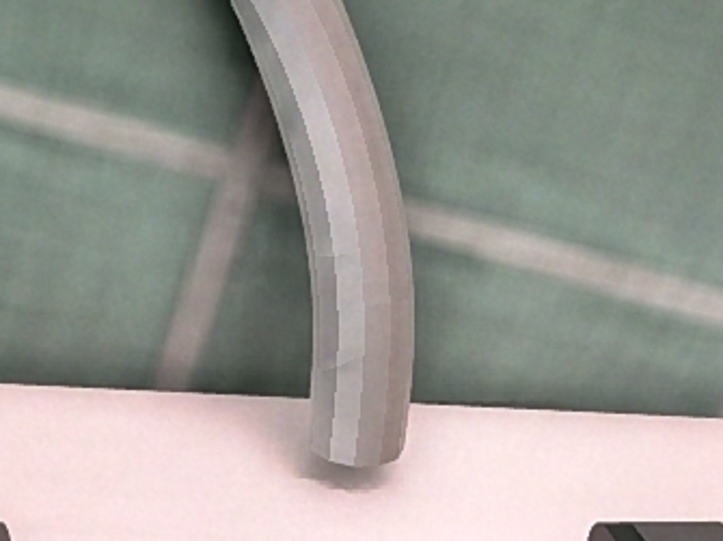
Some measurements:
1. Estimate depth: the spot at x=346, y=188. Give it in centimetres. A rough figure will do. Number only.
11
2. What's the depth of the spot at x=11, y=5 in this frame (centimetres)? A rough figure will do. Number only.
12
3. Tell me how far into the scene the spot at x=644, y=373 sits, measured from the camera. Give it in centimetres. A rough figure will do. Number only.
14
4. Report the depth value at the spot at x=29, y=464. Give it in centimetres. A rough figure will do. Number only.
12
